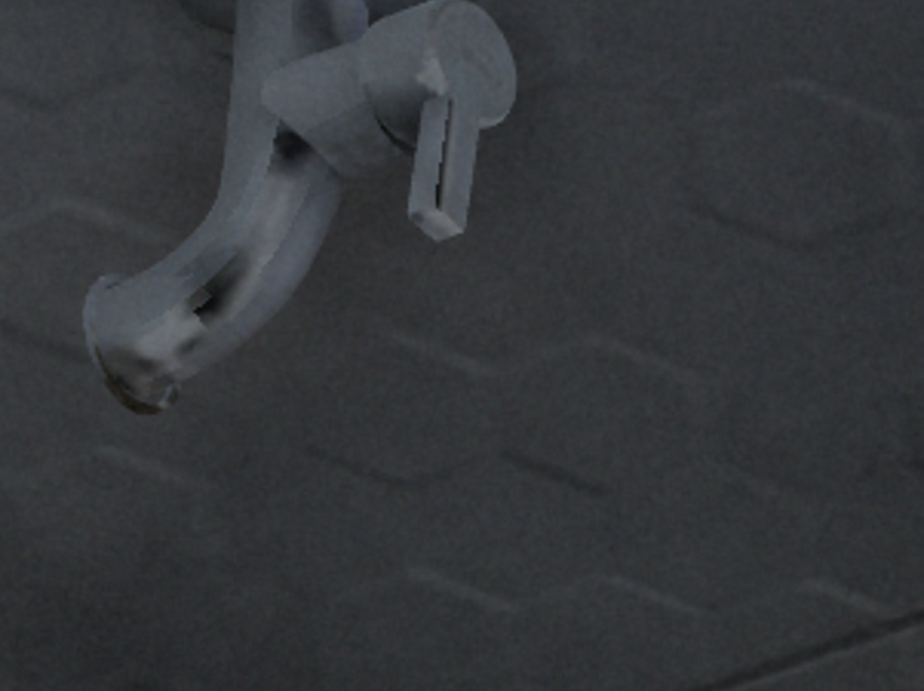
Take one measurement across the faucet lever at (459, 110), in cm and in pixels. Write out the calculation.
True size ≈ 2.5 cm
Endpoints: (396, 134), (515, 90)
Size in pixels = √((515 - 396)² + (134 - 90)²) = 127 px
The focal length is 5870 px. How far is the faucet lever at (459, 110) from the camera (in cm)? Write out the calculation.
Depth = focal length × true size / size in pixels = 5870 × 2.5 / 127 = 115.6 cm
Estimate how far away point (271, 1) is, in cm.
116.7
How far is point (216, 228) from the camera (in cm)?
112.8
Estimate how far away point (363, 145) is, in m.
1.13
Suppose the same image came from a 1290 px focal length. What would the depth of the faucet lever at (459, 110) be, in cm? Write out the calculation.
Depth = focal length × true size / size in pixels = 1290 × 2.5 / 127 = 25.4 cm
